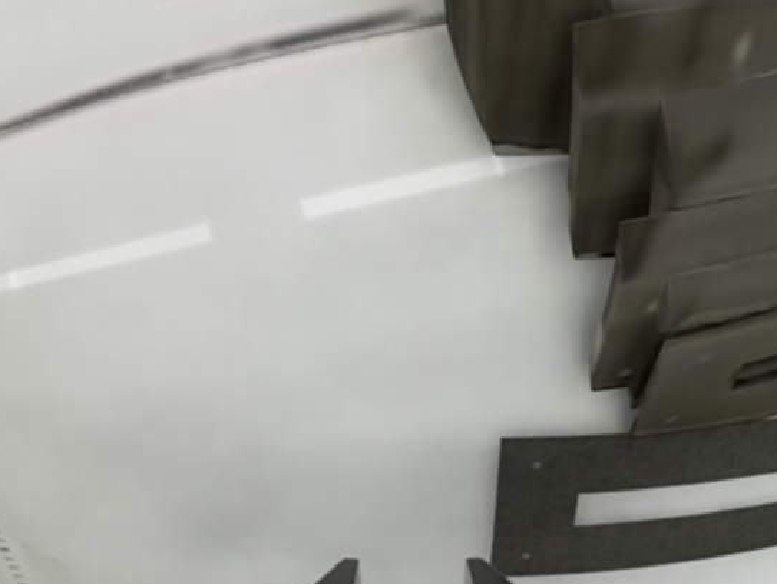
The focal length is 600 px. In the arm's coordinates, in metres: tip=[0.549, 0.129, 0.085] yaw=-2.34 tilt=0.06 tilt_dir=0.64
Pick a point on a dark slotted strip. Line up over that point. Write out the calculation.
Dark slotted strip: at (536, 490)
Spot straight below the gripper: (418, 489)
Error right in the image ≈ 0.035 m
Error up in the image ≈ 0.001 m
Image right, in the arm's axes = (cos(yaw), sin(yaw)) = (cos(-2.34), sin(-2.34)) = (-0.696, -0.718)
Image up, in the arm's axes = (-sin(yaw), cos(yaw)) = (0.718, -0.696)
Move = error right × image right + error up × image up = 0.035 × (-0.696, -0.718) + 0.001 × (0.718, -0.696) = (-0.024, -0.026) m
New position = tip + move = (0.549, 0.129) + (-0.024, -0.026) = (0.525, 0.103) m
Distance to move = √((-0.024)² + (-0.026)²) = 0.035 m
Lined up before moving (within 0.02 m)? 0.035 ≥ 0.02, so no
